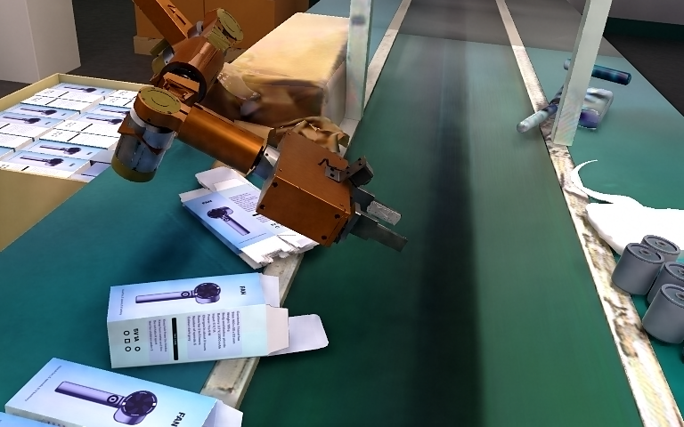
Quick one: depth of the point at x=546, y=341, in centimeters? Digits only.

71.6

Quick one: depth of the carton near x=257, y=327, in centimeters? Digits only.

63.6

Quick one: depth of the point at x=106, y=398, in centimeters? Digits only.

50.5

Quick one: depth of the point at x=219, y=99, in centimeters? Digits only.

107.9

